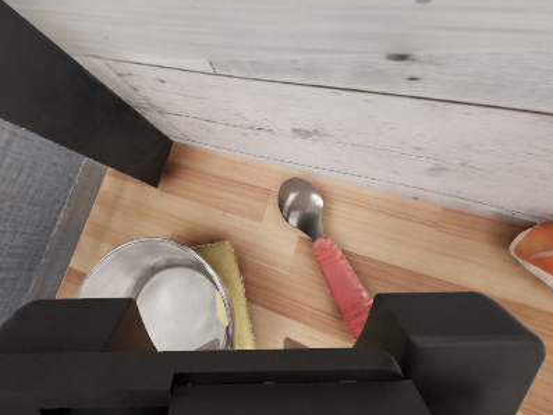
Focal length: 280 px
fingertips—pixel (x=550, y=275) distance? Answer in mm. Number only.
Answer: 173
relative position of the spoon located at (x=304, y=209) wrt fingertips in gripper coords
Answer in mm. Number only. Positive means right and up and forward.
Answer: 40, 41, 79
Report the distance pixel (x=248, y=308) lies ahead of the fingertips along the gripper's heading. Answer in mm. Number only.
Answer: 60
Does the hand's line of travel pass pixel (x=248, y=308) at a distance of 20 mm or less? True or false?
Answer: False.
